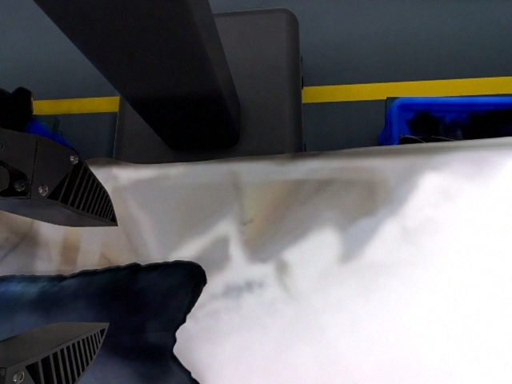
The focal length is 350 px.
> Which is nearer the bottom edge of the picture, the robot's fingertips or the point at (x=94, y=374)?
the point at (x=94, y=374)
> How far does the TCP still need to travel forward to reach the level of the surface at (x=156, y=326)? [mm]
91 millimetres
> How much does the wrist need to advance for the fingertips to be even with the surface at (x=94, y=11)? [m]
0.175 metres
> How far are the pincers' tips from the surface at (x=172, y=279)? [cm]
11.7 centimetres
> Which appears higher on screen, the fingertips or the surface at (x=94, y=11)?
the surface at (x=94, y=11)
